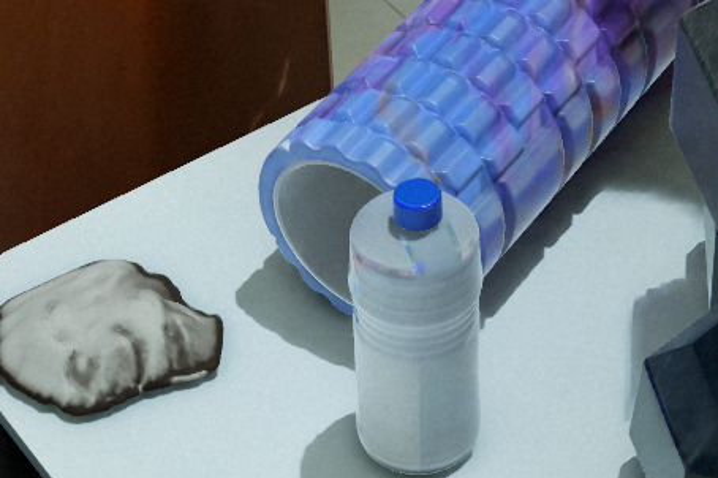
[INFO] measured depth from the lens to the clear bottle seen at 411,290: 106 centimetres
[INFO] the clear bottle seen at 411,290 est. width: 6 centimetres
